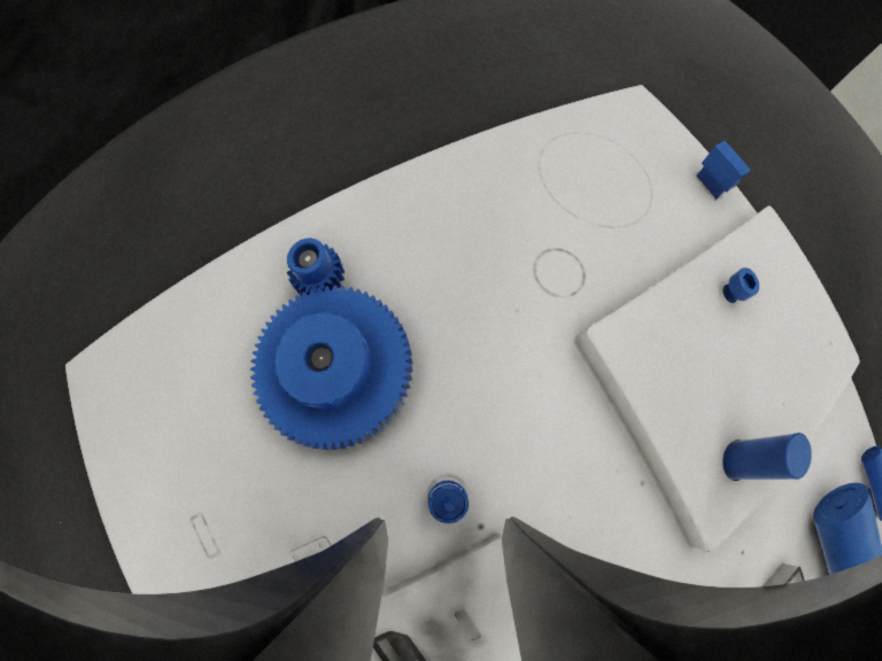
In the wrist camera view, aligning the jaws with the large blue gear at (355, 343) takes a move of 30 millimetres to the left and 31 millimetres up.
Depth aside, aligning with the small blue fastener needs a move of 132 millimetres to the right and 53 millimetres up.
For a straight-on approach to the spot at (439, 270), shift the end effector 2 millimetres to the left and 43 millimetres up.
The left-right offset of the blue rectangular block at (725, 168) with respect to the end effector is 146 millimetres to the right.
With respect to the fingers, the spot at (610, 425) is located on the right.
